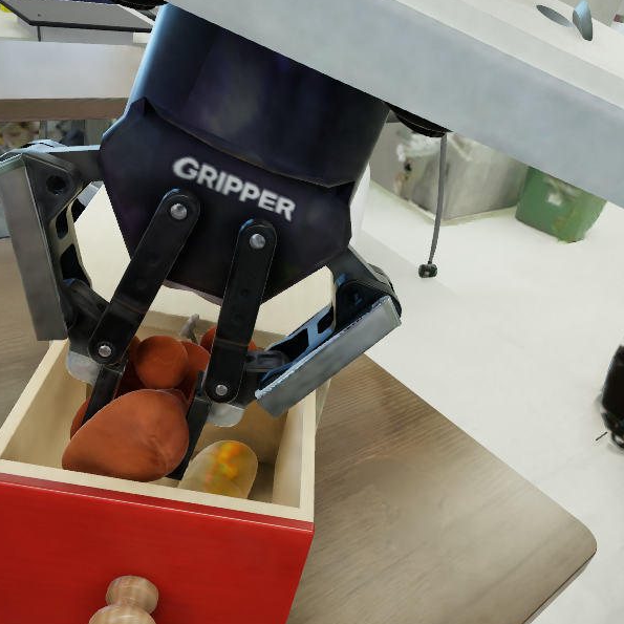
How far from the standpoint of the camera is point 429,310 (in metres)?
2.07

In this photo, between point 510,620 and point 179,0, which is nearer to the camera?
point 179,0

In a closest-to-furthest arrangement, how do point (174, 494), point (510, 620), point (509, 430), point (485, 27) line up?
point (485, 27) → point (174, 494) → point (510, 620) → point (509, 430)

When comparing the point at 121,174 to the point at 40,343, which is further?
the point at 40,343

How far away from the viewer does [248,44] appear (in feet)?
0.57

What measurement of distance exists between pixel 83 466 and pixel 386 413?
250mm

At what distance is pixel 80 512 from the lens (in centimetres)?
22.6

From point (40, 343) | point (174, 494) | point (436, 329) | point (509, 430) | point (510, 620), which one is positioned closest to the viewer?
point (174, 494)

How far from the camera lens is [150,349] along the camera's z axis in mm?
244

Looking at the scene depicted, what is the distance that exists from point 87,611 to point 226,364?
4.32 inches

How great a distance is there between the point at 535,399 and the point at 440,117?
5.877 ft

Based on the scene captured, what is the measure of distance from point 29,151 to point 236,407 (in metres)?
0.11

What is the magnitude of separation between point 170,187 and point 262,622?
16.3cm

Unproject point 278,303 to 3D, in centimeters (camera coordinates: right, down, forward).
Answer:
(-1.6, -0.4, 33.0)

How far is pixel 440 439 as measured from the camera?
44.5 cm

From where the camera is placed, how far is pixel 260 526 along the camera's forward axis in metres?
0.23

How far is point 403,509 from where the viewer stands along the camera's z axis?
1.266 feet

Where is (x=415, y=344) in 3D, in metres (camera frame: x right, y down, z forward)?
(0.287, 0.090, 1.895)

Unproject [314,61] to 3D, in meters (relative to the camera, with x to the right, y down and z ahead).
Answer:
(0.000, -0.043, 0.119)

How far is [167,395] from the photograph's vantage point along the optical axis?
23.5 cm

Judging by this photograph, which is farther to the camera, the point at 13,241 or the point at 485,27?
the point at 13,241

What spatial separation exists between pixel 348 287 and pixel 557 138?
108 mm

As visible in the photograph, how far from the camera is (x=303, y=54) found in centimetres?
11.8
